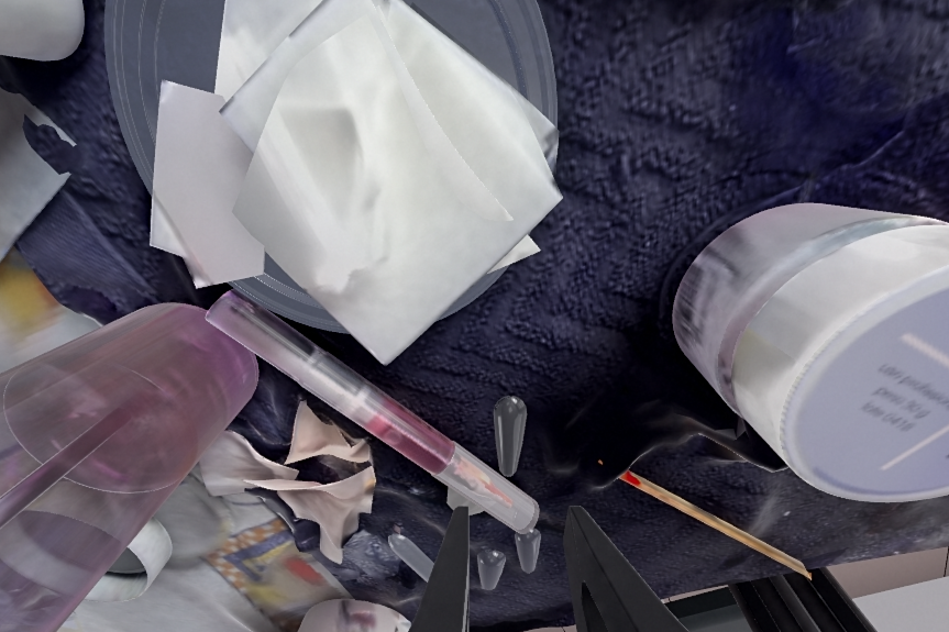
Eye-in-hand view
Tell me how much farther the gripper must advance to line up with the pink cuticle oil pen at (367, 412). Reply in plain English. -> 1.0 in forward.
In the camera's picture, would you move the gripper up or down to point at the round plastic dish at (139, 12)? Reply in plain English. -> Looks like up.
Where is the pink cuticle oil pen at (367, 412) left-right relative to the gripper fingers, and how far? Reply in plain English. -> 1.7 in to the left to line up with the pink cuticle oil pen at (367, 412).
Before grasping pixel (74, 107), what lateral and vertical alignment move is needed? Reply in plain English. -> Move 4.2 in to the left and 3.7 in up.
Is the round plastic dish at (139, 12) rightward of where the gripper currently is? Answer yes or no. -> no
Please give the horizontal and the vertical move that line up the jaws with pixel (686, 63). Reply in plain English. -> Go 1.4 in to the right and 4.0 in up.
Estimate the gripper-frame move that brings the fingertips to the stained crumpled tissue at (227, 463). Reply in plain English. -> The hand-frame displacement from the fingertips to the stained crumpled tissue at (227, 463) is 3.7 in to the left, 0.4 in down and 1.2 in forward.
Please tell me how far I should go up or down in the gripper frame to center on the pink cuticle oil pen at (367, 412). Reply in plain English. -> Estimate: 0.5 in up.
